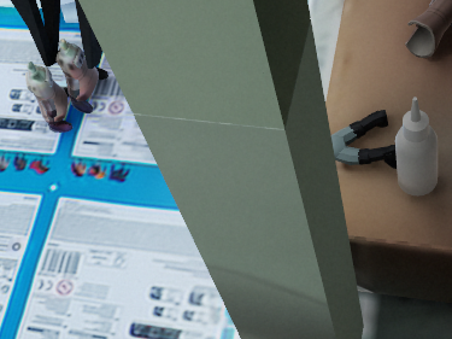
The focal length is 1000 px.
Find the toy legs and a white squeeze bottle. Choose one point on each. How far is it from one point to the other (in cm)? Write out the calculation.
Toy legs: pixel (346, 153), depth ≈ 58.1 cm
White squeeze bottle: pixel (424, 165), depth ≈ 53.8 cm
Gap across the image ≈ 3.4 cm
Depth gap = 58.1 − 53.8 = 4.3 cm
Distance = √(gap across the image² + depth gap²) = √(3.4² + 4.3²) = 5.5 cm
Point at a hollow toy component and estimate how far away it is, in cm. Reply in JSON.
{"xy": [424, 48], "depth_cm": 61.1}
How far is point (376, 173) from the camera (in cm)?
58.2
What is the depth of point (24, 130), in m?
0.730
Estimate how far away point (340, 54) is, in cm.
62.8
